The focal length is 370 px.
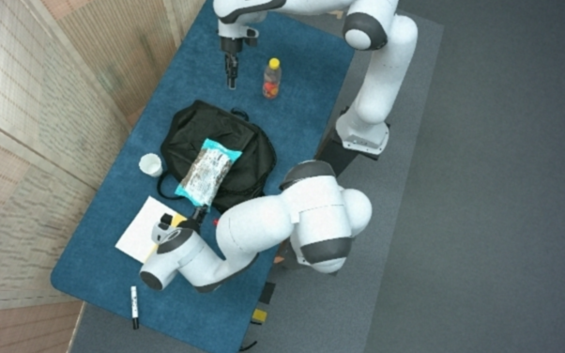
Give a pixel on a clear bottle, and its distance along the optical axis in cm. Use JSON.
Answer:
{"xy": [269, 76], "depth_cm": 139.4}

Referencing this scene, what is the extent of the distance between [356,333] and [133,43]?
1811 millimetres

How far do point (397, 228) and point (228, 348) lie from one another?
1301mm

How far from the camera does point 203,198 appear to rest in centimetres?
124.4

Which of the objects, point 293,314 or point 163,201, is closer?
point 163,201

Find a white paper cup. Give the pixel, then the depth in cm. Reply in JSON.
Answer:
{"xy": [147, 167], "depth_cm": 141.4}

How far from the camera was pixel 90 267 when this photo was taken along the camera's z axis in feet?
4.310

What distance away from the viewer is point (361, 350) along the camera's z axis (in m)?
2.011

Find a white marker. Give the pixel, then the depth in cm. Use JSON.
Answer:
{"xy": [135, 314], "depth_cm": 127.2}

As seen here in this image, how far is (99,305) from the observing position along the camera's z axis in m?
1.284

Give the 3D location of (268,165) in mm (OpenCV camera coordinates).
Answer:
(-52, -42, 1427)

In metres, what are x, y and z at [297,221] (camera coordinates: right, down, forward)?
(0.030, 0.088, 0.733)

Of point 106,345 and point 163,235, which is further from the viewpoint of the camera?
point 106,345

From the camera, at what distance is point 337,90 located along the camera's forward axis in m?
1.606

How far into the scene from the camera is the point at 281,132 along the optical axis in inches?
60.09

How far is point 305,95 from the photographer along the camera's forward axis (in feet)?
5.198

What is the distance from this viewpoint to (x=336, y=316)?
204.4cm

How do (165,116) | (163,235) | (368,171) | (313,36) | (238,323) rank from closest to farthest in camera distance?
1. (163,235)
2. (238,323)
3. (165,116)
4. (313,36)
5. (368,171)

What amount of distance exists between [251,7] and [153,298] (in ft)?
3.294

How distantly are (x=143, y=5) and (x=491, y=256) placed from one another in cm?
226.4
